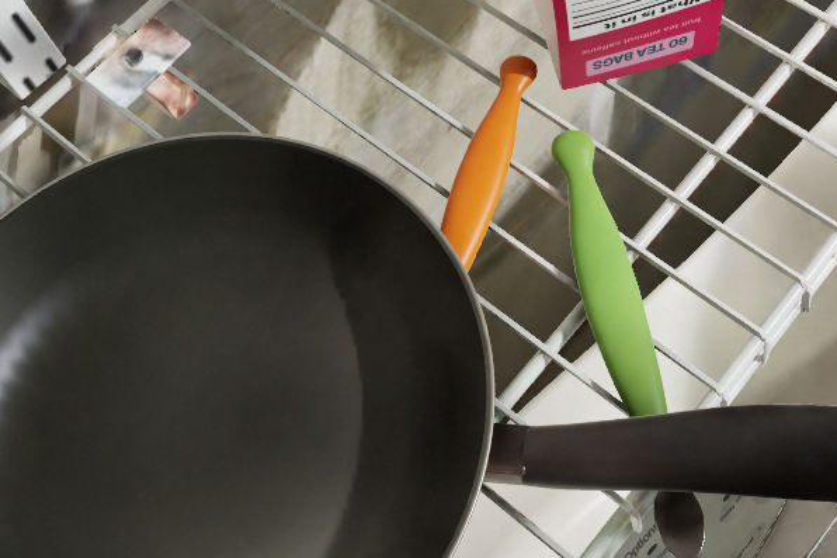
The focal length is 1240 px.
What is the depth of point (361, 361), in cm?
43.9
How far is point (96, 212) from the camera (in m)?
0.45
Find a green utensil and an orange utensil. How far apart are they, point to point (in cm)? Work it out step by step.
Green utensil: at (625, 352), depth: about 42.5 cm
Orange utensil: at (473, 205), depth: about 45.7 cm
Gap across the image: about 7.3 cm
Depth gap = 45.7 - 42.5 = 3.2 cm
Distance = sqrt(gap across the image^2 + depth gap^2) = sqrt(7.3^2 + 3.2^2) = 8.0 cm
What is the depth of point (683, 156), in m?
1.35
